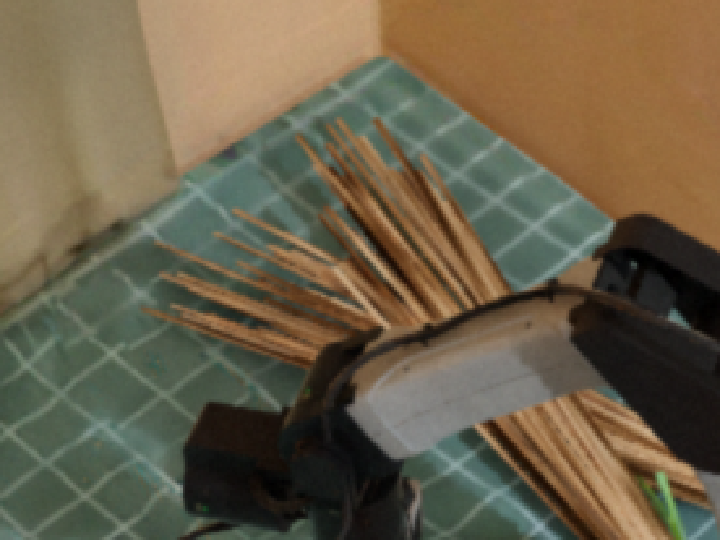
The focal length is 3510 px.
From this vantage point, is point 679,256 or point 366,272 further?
point 366,272

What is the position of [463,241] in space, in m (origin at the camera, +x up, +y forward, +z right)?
(0.020, 2.424, 0.071)

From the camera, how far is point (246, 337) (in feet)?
7.988

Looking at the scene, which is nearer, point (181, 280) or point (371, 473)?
point (371, 473)

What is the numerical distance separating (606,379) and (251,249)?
65.9 cm

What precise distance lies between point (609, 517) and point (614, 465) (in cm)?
4.5

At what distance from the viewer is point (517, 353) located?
1.904 m

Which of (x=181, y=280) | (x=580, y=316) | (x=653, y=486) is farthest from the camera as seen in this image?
(x=181, y=280)

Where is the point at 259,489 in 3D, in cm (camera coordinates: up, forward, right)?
(-12.8, 204.9, -5.8)

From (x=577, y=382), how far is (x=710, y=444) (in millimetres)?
83

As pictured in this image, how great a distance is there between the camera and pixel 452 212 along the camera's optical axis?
2468mm

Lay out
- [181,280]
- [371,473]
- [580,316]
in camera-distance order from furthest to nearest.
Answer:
[181,280] → [371,473] → [580,316]

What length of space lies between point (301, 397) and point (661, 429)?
0.238 metres

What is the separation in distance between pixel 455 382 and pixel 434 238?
1.635 ft

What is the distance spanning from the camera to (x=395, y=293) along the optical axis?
2.429 m

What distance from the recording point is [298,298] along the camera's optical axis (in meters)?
2.439

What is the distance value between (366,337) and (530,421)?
0.331 metres

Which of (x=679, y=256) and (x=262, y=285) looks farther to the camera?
(x=262, y=285)

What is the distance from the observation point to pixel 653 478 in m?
2.303

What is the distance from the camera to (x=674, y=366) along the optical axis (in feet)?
6.029

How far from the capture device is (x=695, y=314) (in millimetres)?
1921

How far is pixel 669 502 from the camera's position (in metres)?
2.242

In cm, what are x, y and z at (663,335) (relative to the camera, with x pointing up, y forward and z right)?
(-3.4, 184.7, 16.0)
